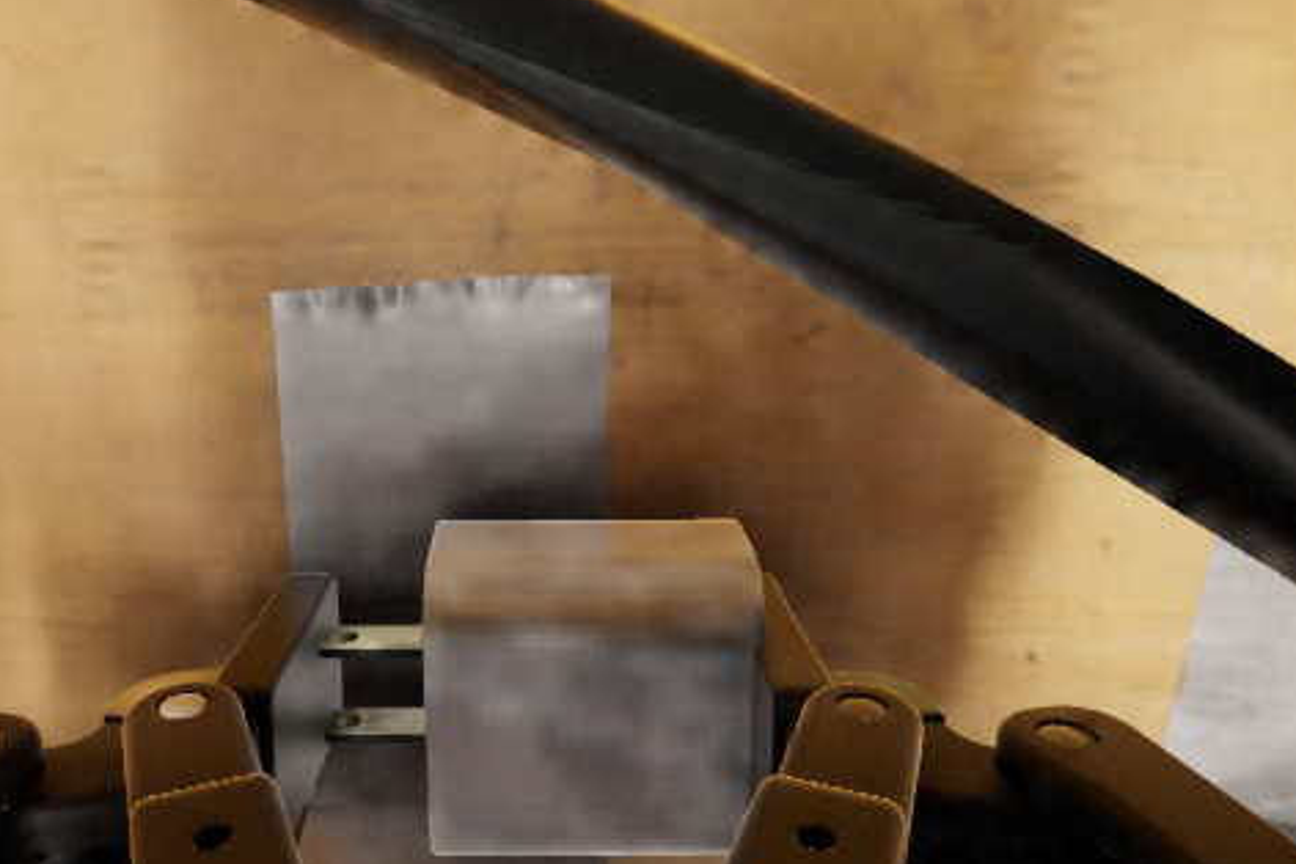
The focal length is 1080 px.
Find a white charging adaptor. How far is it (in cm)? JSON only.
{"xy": [548, 681], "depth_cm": 13.1}
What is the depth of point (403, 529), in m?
0.159
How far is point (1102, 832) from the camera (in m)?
0.095
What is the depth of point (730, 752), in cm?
13.4
